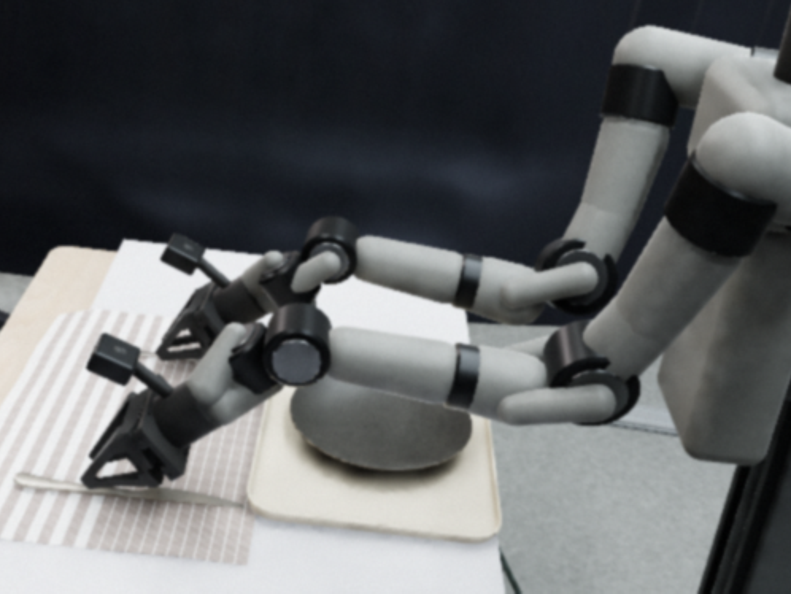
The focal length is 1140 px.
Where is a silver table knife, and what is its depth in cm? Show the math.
Position in the image: (37, 482)
Opposite edges: (13, 479), (241, 503)
Size in pixels = √((241 − 13)² + (503 − 479)²) = 229 px
Actual size ≈ 22.7 cm
Depth = focal length × actual size / size in pixels = 1140 × 22.7 / 229 = 113.0 cm
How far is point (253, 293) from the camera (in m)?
1.324
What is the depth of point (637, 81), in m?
1.289
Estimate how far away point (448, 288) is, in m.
1.292
